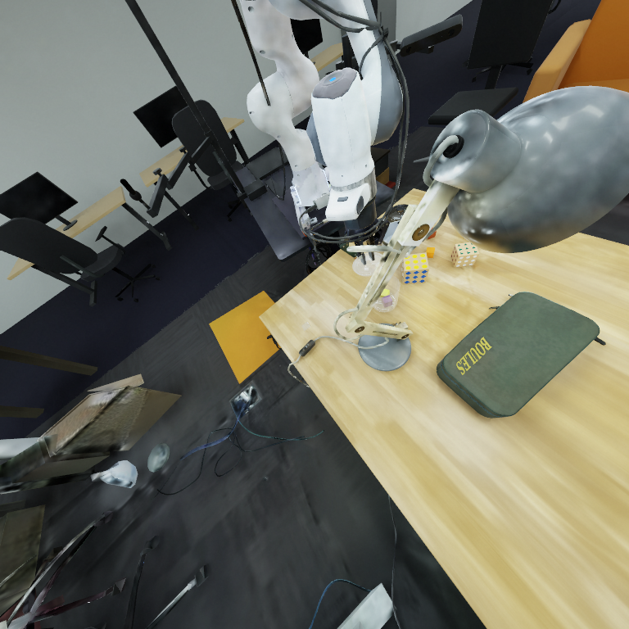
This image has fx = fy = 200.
At what distance from the camera does the desk lamp at (x=549, y=185) appear? Give it in cm.
approximately 17.7 cm
What's the distance to the large wooden cube at (x=418, y=269) from the camera position? Give it in cm.
approximately 61.2 cm
Find the depth of the dark green case at (x=522, y=352). Give it in cm.
approximately 43.0 cm
What distance separates the wooden puzzle cube at (x=460, y=255) from the dark green case at (x=522, y=352)? Give it in cm.
approximately 32.1 cm
